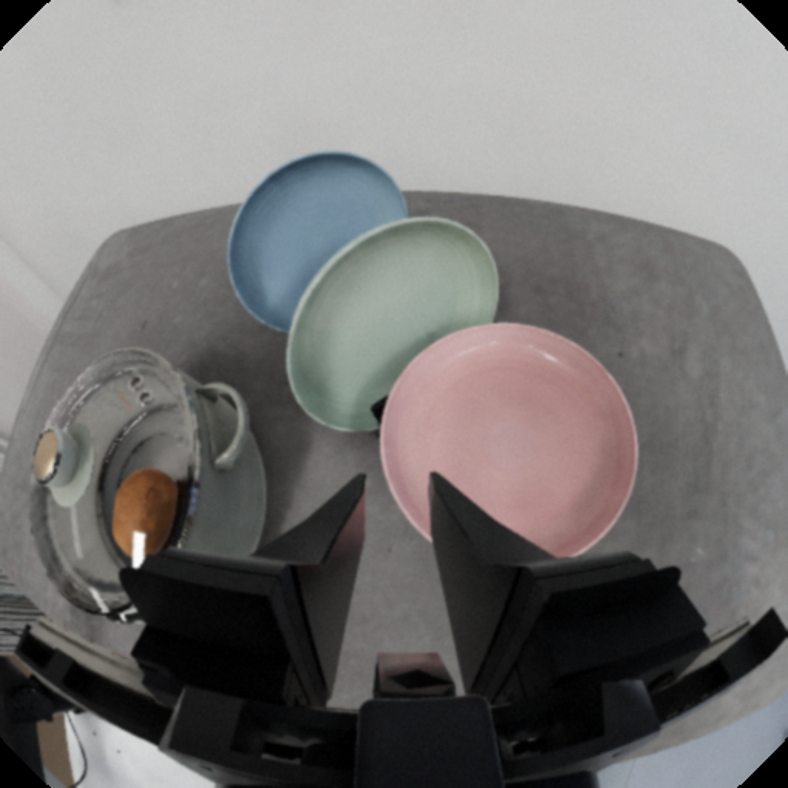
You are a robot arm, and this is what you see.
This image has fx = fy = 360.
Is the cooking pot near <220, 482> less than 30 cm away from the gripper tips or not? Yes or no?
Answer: yes
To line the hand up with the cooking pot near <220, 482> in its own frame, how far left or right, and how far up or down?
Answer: left by 13.3 cm and down by 7.4 cm
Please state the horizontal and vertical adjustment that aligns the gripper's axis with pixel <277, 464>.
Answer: left by 12.2 cm and down by 11.7 cm
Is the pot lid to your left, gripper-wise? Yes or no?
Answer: yes
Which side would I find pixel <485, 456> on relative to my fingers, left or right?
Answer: right
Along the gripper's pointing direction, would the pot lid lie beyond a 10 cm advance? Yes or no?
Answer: no
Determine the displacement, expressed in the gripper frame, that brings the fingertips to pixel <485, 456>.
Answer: right by 6.8 cm, down by 6.0 cm and forward by 12.7 cm
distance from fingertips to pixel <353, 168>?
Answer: 31.6 cm
